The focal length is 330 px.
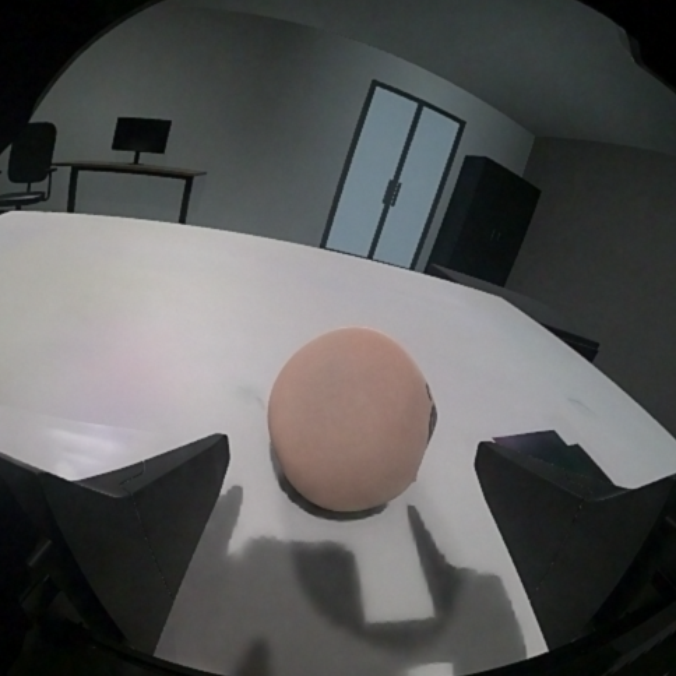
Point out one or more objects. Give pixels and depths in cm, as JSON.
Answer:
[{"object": "rounded peach-colored toy", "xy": [356, 391], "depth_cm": 12.1}]

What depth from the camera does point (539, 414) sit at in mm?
302

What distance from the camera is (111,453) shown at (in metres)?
0.133

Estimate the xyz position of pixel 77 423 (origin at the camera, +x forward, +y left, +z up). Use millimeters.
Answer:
(137, 143, -46)

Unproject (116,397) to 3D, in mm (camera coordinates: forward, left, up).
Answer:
(166, 134, -35)

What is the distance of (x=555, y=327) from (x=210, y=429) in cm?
135.1

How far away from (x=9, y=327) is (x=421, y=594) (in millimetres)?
333

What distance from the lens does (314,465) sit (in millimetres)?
115

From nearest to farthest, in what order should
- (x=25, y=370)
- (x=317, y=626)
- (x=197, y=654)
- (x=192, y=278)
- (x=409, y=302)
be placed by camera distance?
(x=197, y=654) < (x=317, y=626) < (x=25, y=370) < (x=192, y=278) < (x=409, y=302)

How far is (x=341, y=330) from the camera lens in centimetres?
15.4

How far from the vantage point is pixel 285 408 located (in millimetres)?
127

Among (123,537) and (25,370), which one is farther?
(25,370)

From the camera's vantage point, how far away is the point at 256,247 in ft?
1.801

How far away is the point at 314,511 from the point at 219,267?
35.2cm

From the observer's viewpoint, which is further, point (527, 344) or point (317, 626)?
point (527, 344)

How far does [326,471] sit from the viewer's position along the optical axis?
0.115 metres

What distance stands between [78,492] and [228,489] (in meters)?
0.115

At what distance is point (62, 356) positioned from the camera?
0.572 ft
